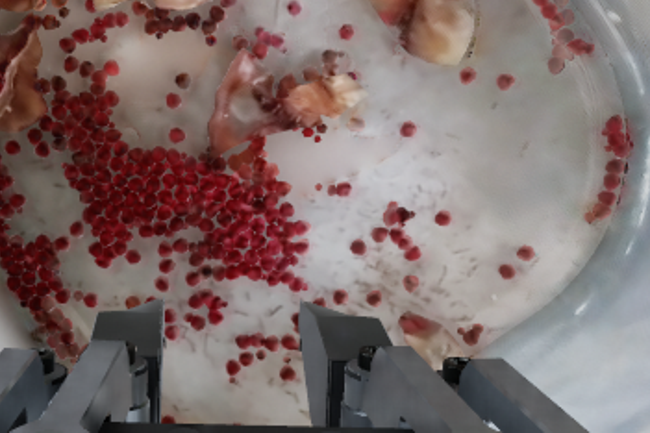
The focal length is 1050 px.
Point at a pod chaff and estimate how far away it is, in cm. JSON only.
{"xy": [25, 43], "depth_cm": 30.1}
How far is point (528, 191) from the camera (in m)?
0.302
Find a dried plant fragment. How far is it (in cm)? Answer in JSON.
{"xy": [258, 117], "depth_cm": 29.8}
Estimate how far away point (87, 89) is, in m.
0.308
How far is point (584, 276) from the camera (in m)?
0.305
